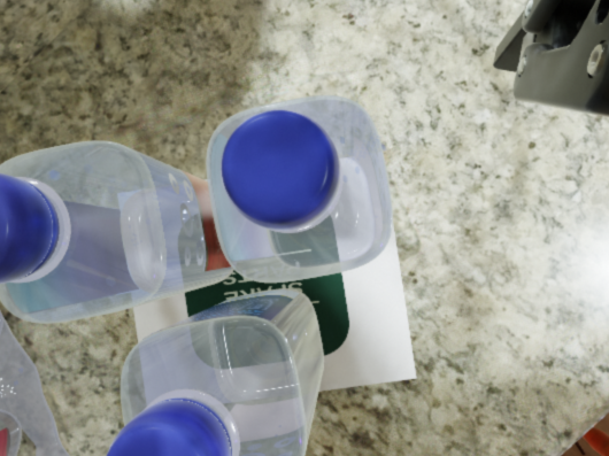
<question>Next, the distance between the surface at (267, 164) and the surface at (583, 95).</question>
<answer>6.8 cm.</answer>
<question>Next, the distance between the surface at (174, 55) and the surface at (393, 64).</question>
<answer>16.2 cm.</answer>
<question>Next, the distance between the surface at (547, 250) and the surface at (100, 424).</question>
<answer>34.8 cm.</answer>
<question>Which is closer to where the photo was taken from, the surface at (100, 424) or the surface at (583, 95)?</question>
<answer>The surface at (583, 95).</answer>
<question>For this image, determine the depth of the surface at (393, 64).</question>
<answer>36.7 cm.</answer>
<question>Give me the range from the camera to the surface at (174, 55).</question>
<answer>38.3 cm.</answer>
